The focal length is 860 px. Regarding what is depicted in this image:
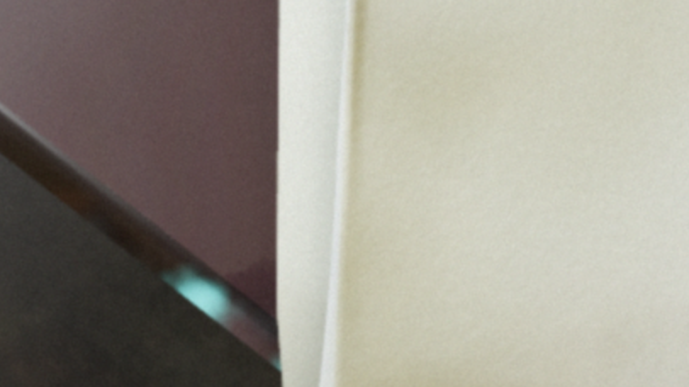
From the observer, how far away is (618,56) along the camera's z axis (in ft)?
0.397

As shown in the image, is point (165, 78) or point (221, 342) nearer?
point (165, 78)

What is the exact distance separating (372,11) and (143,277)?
11.90 inches

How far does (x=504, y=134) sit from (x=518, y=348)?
1.22 inches

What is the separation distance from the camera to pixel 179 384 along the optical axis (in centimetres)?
39.7

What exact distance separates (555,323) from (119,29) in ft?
0.251

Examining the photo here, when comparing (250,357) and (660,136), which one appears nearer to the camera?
(660,136)

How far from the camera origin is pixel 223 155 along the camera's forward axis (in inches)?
5.08

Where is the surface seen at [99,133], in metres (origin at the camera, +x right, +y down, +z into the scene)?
(-0.037, -0.009, 0.127)

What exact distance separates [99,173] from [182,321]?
27.5 cm

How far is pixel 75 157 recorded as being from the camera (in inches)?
5.02

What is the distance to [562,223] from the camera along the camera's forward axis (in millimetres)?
125

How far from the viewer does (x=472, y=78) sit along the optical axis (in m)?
0.116

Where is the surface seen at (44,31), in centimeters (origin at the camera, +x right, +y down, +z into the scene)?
(-4.4, -2.4, 12.4)

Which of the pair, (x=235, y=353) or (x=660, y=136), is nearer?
(x=660, y=136)

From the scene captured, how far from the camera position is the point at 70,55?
4.93 inches

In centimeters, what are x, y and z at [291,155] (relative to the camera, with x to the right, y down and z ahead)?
(-0.8, -0.6, 12.8)

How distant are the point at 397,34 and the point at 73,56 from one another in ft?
0.160

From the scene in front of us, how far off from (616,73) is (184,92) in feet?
0.200

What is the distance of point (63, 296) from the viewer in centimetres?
38.7

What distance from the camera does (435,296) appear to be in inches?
4.69
